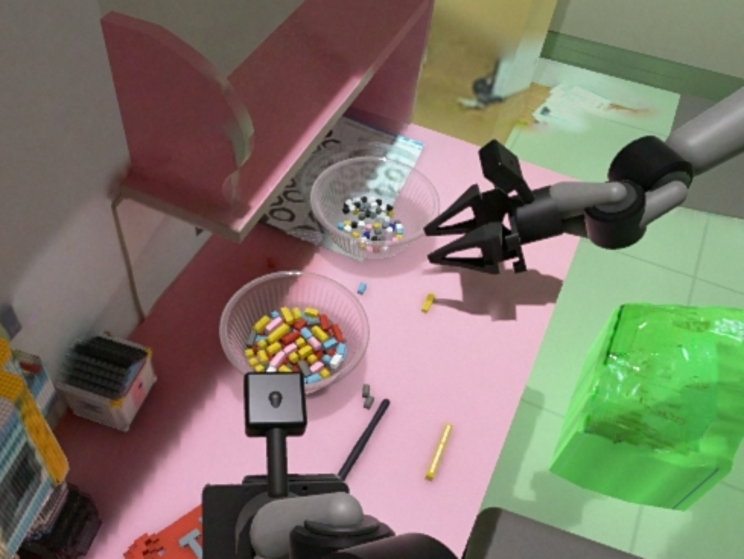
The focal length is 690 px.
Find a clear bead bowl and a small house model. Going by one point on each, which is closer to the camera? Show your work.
Clear bead bowl: at (353, 313), depth ≈ 77.9 cm
Small house model: at (107, 361), depth ≈ 70.5 cm
Comparison: 70.5 < 77.9
Answer: small house model
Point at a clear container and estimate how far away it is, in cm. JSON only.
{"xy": [420, 192], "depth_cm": 90.6}
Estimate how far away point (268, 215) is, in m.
0.945
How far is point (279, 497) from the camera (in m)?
0.445
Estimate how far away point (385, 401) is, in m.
0.756
